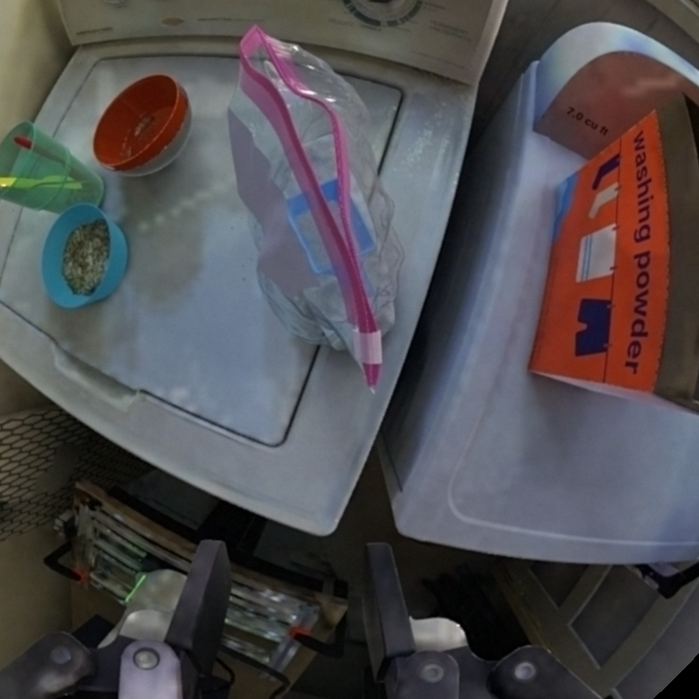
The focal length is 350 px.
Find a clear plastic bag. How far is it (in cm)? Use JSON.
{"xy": [278, 179], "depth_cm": 15.9}
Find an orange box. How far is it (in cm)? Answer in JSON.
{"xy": [630, 277], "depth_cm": 19.0}
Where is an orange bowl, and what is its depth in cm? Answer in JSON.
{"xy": [143, 101], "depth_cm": 33.2}
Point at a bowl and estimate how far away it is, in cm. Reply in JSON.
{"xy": [176, 146], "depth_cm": 31.4}
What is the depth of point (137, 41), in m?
0.39
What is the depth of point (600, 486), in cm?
30.8
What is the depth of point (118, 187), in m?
0.37
